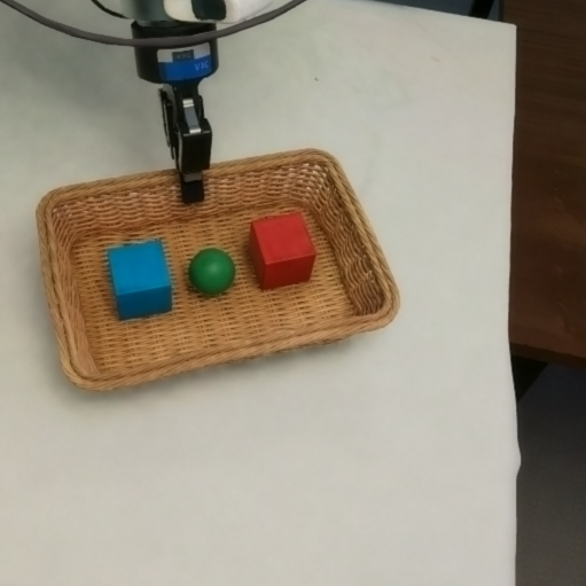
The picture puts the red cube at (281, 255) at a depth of 721 millimetres.
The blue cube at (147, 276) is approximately 51 millimetres in width.
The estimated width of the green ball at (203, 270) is 43 millimetres.
